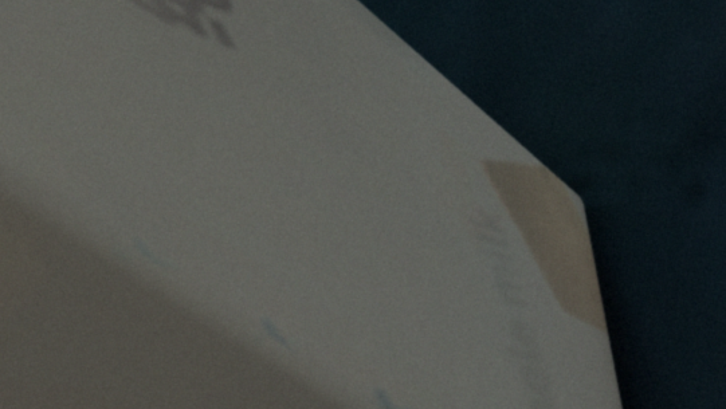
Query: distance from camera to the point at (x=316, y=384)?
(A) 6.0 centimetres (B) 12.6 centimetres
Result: B
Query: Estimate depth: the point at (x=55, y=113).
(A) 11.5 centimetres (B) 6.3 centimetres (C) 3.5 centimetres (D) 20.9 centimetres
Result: A
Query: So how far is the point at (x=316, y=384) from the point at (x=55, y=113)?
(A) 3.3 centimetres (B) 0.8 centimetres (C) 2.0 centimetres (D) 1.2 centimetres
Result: A
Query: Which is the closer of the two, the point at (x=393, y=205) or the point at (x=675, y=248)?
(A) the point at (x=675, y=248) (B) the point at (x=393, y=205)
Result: B
